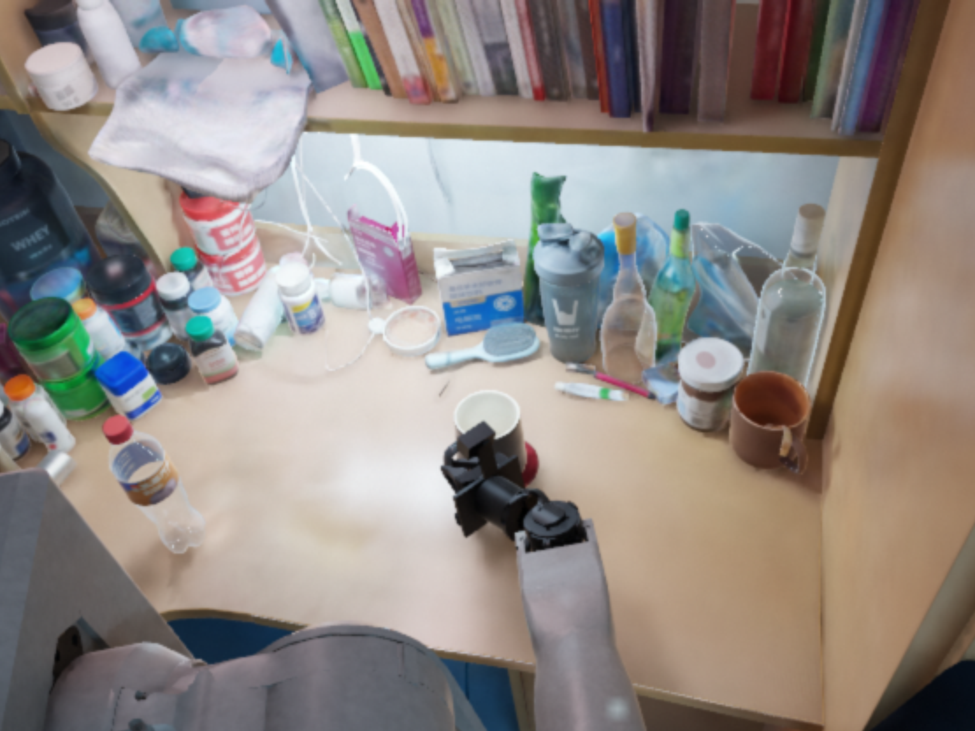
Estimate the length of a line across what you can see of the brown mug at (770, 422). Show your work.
True size ≈ 12.9 cm
Edge pixels: (766, 469), (775, 372)
Size in the image = √((775 − 766)² + (469 − 372)²) = 97 px
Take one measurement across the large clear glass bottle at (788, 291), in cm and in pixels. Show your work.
True size ≈ 7.7 cm
Edge pixels: (764, 286), (825, 299)
Size in the image = √((825 − 764)² + (299 − 286)²) = 62 px
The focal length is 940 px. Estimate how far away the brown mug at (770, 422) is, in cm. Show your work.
Depth = focal length × true size ÷ size in the image = 940 × 12.9 ÷ 97 = 125.0 cm
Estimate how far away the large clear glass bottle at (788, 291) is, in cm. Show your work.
Depth = focal length × true size ÷ size in the image = 940 × 7.7 ÷ 62 = 116.7 cm
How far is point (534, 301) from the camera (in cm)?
148.6
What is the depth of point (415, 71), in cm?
105.0
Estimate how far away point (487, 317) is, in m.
1.475
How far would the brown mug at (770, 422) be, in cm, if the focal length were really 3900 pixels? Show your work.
Depth = focal length × true size ÷ size in the image = 3900 × 12.9 ÷ 97 = 518.7 cm
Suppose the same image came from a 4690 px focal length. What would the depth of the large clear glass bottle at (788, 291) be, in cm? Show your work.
Depth = focal length × true size ÷ size in the image = 4690 × 7.7 ÷ 62 = 582.5 cm
